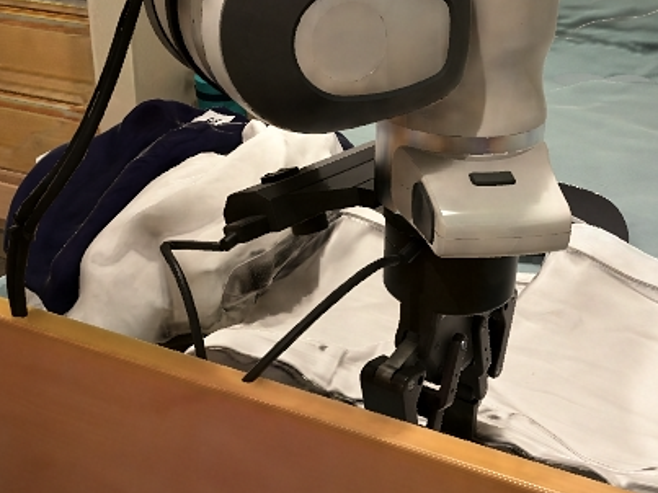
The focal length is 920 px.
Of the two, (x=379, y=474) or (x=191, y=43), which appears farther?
(x=191, y=43)

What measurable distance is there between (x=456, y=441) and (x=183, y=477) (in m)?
0.141

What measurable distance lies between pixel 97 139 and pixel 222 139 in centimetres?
12.4

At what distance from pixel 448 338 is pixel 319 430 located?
13.2 centimetres

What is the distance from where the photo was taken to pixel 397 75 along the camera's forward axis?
387 mm

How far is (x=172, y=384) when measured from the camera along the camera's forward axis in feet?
1.406

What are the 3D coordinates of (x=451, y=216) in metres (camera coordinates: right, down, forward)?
(0.054, -0.013, 0.405)

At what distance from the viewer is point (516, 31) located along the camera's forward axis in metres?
0.414

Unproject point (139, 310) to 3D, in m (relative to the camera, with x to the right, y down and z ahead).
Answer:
(-0.146, 0.050, 0.719)

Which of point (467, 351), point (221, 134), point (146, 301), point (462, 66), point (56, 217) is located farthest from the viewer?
point (221, 134)

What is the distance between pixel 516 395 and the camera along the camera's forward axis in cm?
68.9

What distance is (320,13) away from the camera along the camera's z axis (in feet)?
1.201

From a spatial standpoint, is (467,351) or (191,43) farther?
(467,351)

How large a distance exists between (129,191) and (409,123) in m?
0.399

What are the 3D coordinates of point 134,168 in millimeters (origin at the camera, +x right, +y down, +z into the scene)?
(-167, -67, 797)

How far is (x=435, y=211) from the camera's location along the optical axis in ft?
1.347

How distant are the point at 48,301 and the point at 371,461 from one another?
435 mm

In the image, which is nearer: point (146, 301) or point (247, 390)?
point (247, 390)

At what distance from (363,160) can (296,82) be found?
0.161m

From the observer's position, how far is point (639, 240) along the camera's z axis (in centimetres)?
100.0

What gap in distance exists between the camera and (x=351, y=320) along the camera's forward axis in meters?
0.791

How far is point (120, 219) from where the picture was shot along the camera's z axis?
2.436ft

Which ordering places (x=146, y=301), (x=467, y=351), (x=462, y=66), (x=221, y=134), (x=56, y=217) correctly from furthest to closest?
(x=221, y=134) > (x=56, y=217) > (x=146, y=301) > (x=467, y=351) > (x=462, y=66)
